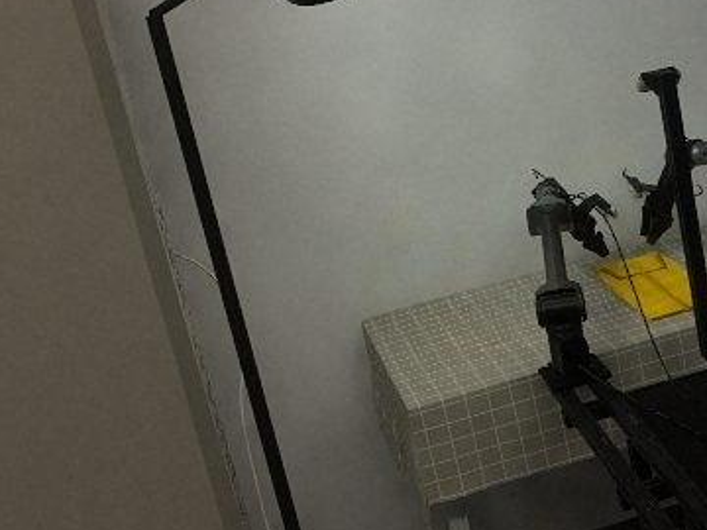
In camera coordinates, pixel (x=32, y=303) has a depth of 2.53 m.
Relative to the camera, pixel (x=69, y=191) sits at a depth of 2.49 m.
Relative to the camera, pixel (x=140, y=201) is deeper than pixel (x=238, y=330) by 0.47 m.
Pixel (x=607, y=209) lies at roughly 2.87 m from the camera.
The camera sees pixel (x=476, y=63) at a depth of 2.92 m.
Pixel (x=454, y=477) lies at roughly 2.56 m from the camera.
